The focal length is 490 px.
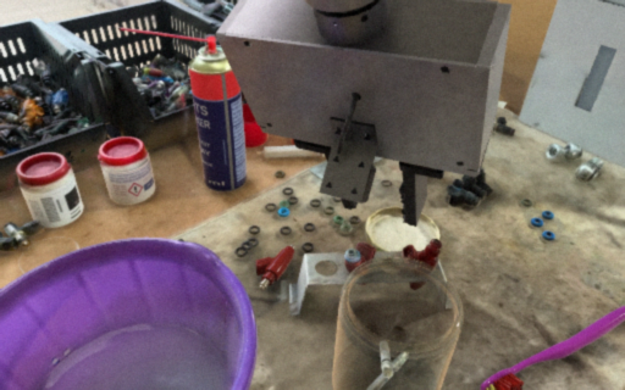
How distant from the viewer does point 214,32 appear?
2.359 ft

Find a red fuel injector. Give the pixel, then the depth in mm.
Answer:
(276, 271), 484 mm

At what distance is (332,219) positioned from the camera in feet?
1.881

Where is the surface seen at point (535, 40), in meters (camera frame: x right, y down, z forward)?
(0.484, -0.335, 1.066)

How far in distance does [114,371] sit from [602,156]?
676 millimetres

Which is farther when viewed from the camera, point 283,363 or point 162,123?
point 162,123

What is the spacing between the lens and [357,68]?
0.787 ft

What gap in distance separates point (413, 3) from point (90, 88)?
491mm

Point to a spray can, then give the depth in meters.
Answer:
(220,176), 0.593 meters

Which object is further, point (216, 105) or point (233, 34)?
point (216, 105)

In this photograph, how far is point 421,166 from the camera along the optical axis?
0.295 m

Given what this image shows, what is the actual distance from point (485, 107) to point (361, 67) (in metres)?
0.061

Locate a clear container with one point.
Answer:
[396, 339]

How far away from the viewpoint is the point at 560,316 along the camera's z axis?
47.2cm

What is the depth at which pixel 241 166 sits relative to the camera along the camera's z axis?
600 millimetres

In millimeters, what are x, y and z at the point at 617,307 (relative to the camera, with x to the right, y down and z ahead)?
(299, 111, 482)

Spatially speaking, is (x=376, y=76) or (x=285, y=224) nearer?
(x=376, y=76)

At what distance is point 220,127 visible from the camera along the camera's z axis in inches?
21.69

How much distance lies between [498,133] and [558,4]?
18.8cm

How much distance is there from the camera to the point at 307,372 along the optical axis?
416 mm
